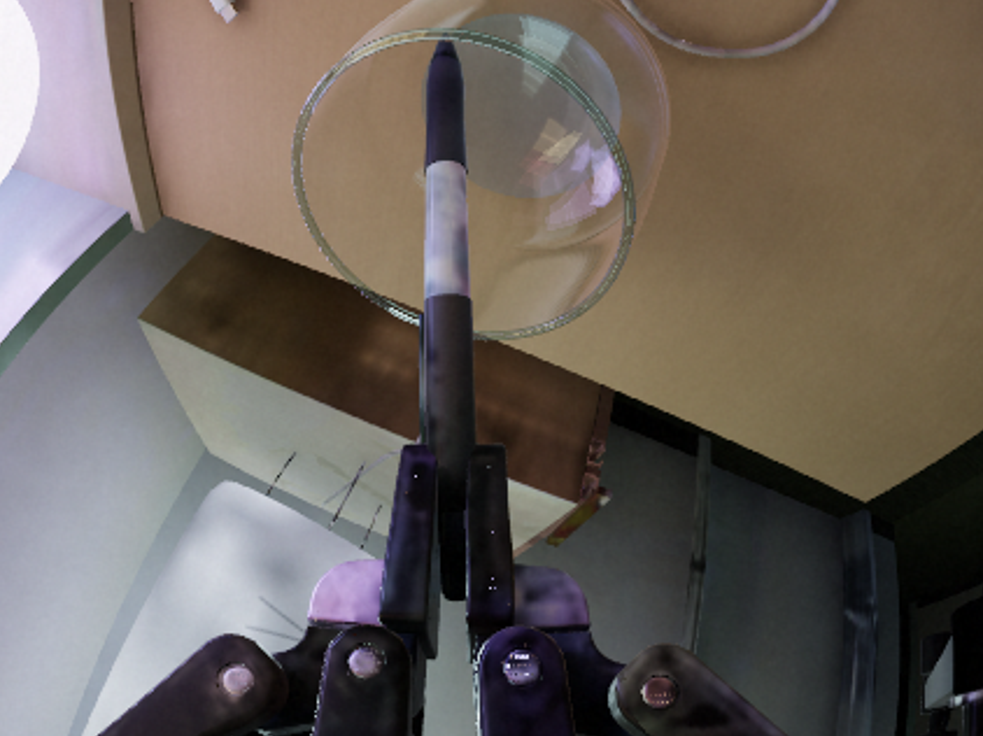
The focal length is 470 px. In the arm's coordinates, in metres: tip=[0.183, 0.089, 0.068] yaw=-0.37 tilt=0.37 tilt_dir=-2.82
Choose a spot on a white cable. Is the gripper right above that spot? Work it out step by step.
White cable: pixel (772, 47)
Going straight down, the gripper lands at: (503, 336)
Error right in the picture ≈ 0.067 m
Error up in the picture ≈ 0.072 m
Picture right, in the arm's axes = (cos(yaw), sin(yaw)) = (cos(-0.37), sin(-0.37)) = (0.932, -0.362)
Picture up, in the arm's axes = (-sin(yaw), cos(yaw)) = (0.362, 0.932)
Move = error right × picture right + error up × picture up = 0.067 × (0.932, -0.362) + 0.072 × (0.362, 0.932) = (0.089, 0.043) m
New position = tip + move = (0.183, 0.089) + (0.089, 0.043) = (0.272, 0.132) m
Length of the move = √(0.089² + 0.043²) = 0.099 m
Lined up (within 0.02 m)? 0.099 ≥ 0.02, so no
